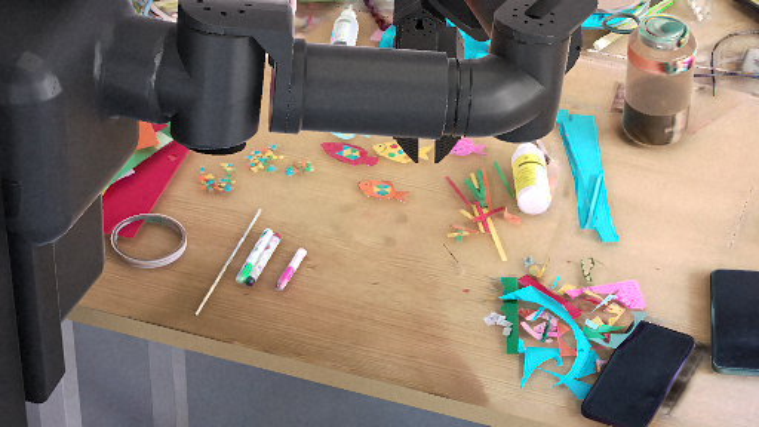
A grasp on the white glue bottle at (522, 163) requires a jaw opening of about 4 cm.
